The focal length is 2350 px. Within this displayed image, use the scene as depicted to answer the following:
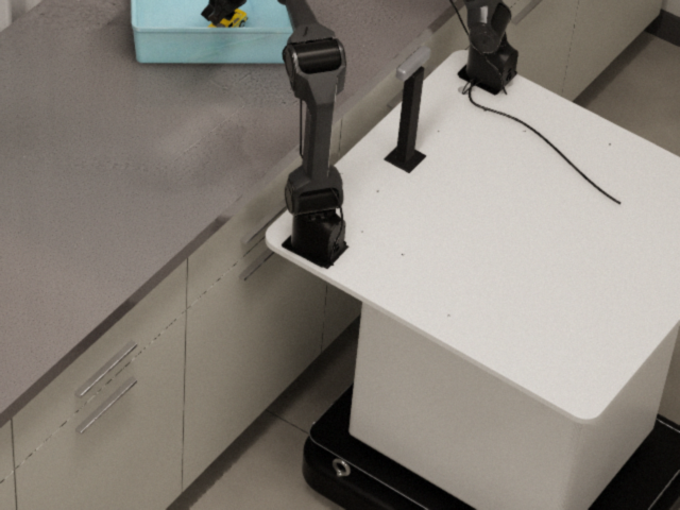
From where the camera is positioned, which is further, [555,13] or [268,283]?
[555,13]

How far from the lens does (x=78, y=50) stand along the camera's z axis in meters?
4.506

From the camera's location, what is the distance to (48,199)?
4.229 metres

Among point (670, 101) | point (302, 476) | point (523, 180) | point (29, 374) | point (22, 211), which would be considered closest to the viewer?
point (29, 374)

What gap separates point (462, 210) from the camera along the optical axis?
173.98 inches

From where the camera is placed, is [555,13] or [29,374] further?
[555,13]

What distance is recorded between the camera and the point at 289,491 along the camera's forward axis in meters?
4.887

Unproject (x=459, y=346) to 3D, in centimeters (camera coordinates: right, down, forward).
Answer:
(21.3, 16.3, 418.6)

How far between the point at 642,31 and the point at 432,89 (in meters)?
1.457

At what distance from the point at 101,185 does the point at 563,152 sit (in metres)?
0.912

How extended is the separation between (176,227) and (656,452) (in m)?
1.230

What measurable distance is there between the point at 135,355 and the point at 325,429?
70.0 cm

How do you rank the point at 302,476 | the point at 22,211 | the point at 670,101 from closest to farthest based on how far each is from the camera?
the point at 22,211 < the point at 302,476 < the point at 670,101

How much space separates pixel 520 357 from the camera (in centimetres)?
417.8

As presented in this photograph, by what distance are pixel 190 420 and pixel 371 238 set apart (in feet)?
1.821

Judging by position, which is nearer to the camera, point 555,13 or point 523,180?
point 523,180

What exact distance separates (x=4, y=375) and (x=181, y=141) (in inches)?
25.19

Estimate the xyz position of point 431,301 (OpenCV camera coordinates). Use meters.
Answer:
(0.166, 0.084, 4.257)

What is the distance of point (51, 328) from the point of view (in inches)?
158.23

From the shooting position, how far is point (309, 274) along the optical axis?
15.602 ft

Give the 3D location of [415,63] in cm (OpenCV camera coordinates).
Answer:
(13.9, -35.2, 431.8)

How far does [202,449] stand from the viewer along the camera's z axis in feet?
15.494

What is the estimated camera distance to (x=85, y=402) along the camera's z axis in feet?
13.671
